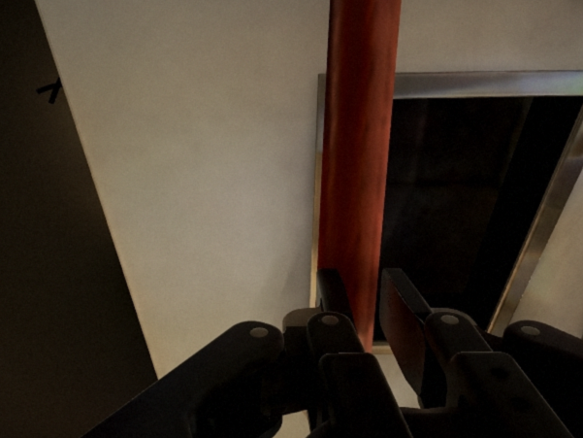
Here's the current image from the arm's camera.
how far away is the spot at (26, 274) from the camera in this shot 1.663 m from the camera.
Depth to the reddish-brown stick at (373, 51), please. 0.144 m.
If you measured from the camera, would the spot at (73, 45) or the spot at (355, 412) be closer? Pretty sure it's the spot at (355, 412).
How distant is the spot at (300, 152) from the reddish-brown stick at (373, 51)? Around 0.173 m, point to point.
The spot at (535, 168) is how far from the spot at (26, 274)? About 1.729 m apart.
Compute the depth difference, the spot at (535, 168) minus the spot at (497, 374). I'd say 0.266 m.
Camera distance of the spot at (265, 143)? It's 0.311 m away.
